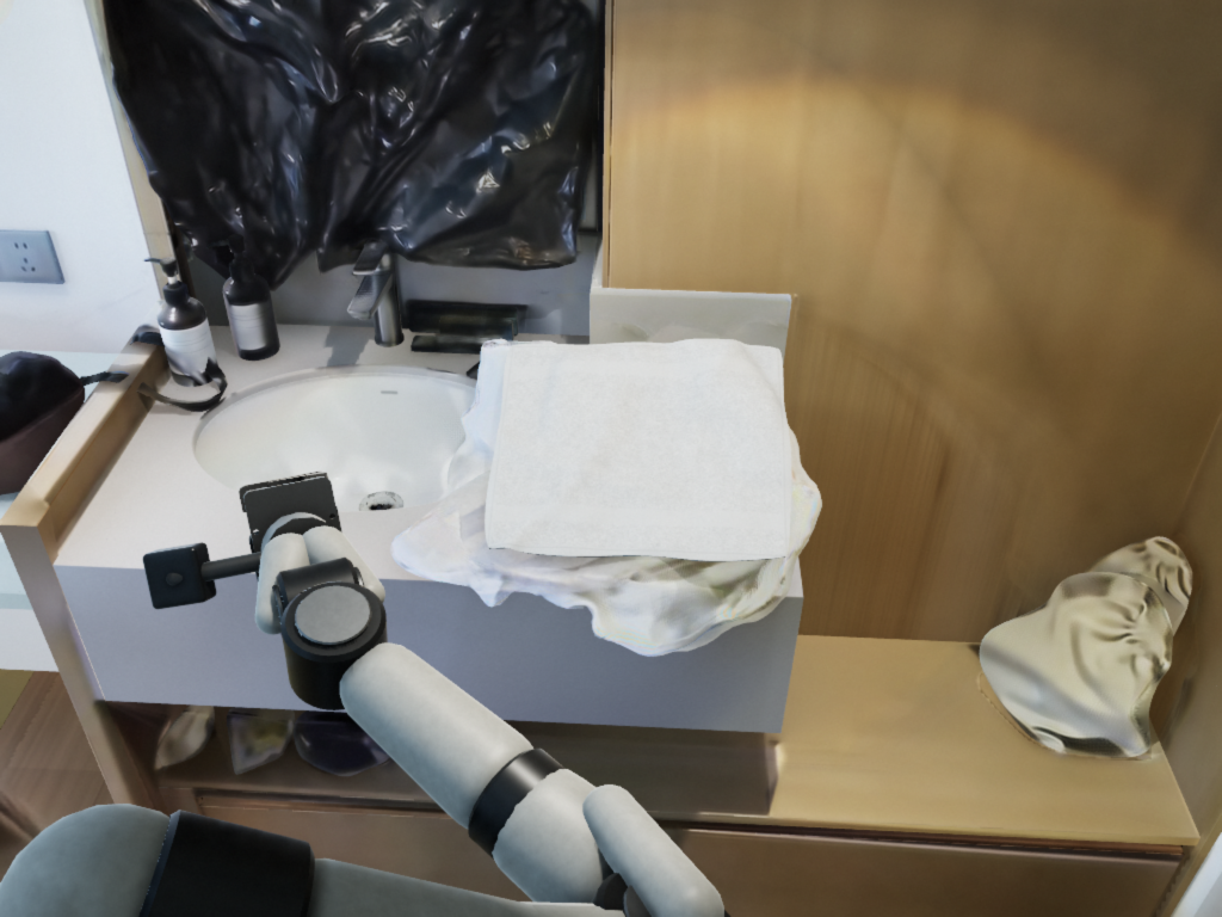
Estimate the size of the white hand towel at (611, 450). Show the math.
True size ≈ 31.8 cm
Opposite edges: (494, 450), (791, 450)
Apparent size = 791 − 494 = 297 px
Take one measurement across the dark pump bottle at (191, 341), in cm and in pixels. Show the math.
True size ≈ 6.0 cm
Opposite edges: (164, 348), (211, 337)
Apparent size = √((211 − 164)² + (348 − 337)²) = 48 px
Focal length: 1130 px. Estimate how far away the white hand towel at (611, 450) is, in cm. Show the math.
Depth = focal length × true size / apparent size = 1130 × 31.8 / 297 = 121.0 cm
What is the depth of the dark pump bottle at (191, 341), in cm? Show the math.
Depth = focal length × true size / apparent size = 1130 × 6.0 / 48 = 141.2 cm
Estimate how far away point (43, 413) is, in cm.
140.9
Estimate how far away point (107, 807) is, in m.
0.465
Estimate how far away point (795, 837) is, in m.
1.556
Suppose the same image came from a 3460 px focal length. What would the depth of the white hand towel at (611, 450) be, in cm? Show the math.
Depth = focal length × true size / apparent size = 3460 × 31.8 / 297 = 370.5 cm
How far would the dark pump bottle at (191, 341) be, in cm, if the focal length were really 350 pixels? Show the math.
Depth = focal length × true size / apparent size = 350 × 6.0 / 48 = 43.8 cm
